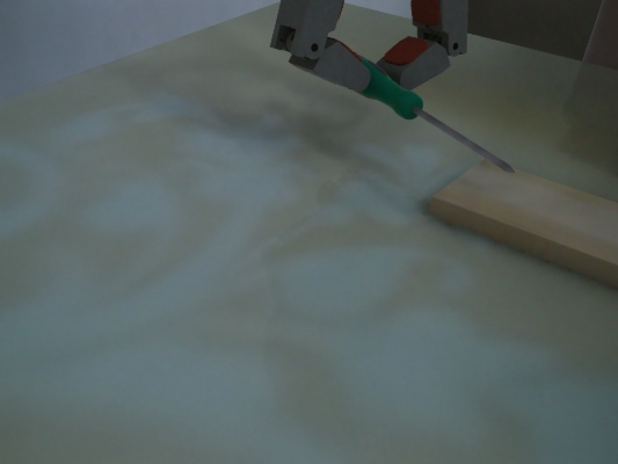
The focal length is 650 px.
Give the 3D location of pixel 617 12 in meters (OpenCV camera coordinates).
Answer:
(0.389, -0.277, 0.812)

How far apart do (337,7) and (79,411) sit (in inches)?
11.95

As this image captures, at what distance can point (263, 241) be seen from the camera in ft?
1.396

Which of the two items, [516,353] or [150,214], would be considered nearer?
[516,353]

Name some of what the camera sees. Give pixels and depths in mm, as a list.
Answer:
- green screwdriver (386,93): 479 mm
- light wooden plank (518,216): 446 mm

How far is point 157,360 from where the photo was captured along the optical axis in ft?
1.092

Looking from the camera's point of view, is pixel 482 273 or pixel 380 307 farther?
pixel 482 273

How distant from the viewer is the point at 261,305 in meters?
0.374

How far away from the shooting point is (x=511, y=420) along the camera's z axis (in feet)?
1.047

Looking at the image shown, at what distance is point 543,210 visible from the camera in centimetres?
45.5

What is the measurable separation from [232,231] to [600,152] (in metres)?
0.352

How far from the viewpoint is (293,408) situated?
1.031 feet

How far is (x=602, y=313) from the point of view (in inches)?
15.47

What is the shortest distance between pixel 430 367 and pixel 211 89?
38.3 centimetres

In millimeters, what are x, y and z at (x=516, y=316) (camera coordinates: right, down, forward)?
(124, 50, 385)

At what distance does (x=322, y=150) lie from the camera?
0.539 meters

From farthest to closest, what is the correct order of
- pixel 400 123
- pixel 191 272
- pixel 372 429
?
pixel 400 123, pixel 191 272, pixel 372 429

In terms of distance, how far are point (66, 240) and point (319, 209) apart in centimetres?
17.1
